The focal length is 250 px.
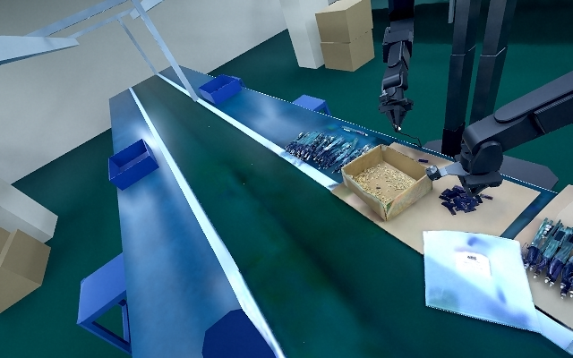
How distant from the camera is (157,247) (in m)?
0.962

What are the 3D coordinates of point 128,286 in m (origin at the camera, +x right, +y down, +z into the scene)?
(-0.549, 0.375, 0.866)

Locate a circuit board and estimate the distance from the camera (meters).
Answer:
(542, 229), 0.559 meters

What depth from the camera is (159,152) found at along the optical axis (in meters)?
1.608

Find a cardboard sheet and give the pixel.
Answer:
(405, 222)

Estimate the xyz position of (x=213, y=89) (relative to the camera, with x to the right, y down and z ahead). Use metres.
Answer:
(-0.626, -0.772, 2.139)

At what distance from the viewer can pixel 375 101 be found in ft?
8.370

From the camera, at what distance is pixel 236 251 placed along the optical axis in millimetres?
822

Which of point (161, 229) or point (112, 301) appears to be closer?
point (161, 229)

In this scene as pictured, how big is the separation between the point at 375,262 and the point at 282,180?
48.4 cm

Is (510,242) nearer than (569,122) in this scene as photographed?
No

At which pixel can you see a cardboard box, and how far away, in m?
[398,168], 0.822 m

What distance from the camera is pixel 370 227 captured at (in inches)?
28.30

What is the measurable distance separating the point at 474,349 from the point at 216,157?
1195mm

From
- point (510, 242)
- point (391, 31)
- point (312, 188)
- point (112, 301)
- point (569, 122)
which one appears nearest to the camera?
point (569, 122)

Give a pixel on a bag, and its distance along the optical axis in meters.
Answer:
(456, 258), 0.572 meters

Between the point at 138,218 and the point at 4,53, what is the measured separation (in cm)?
71.9

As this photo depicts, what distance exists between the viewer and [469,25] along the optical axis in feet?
2.670

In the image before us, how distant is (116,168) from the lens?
1577mm

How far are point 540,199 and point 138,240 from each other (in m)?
1.325

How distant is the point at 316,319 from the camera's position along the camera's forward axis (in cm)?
59.2
